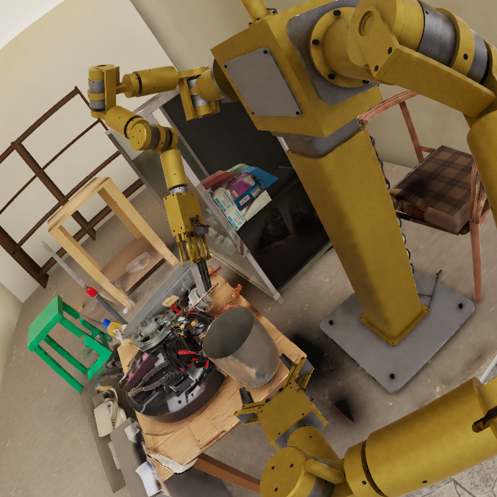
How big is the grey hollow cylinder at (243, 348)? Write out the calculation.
Real size ≈ 18.0 cm
Edge pixels: (214, 319), (272, 376)
Apparent size = √((272 − 214)² + (376 − 319)²) = 81 px
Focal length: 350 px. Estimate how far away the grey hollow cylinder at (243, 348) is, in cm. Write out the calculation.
Depth = focal length × real size ÷ apparent size = 350 × 18.0 ÷ 81 = 77.8 cm
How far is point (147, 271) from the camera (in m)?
2.304
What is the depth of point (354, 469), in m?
0.257
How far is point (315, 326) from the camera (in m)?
1.406
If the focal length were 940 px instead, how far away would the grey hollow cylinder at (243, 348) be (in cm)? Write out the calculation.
Depth = focal length × real size ÷ apparent size = 940 × 18.0 ÷ 81 = 208.9 cm
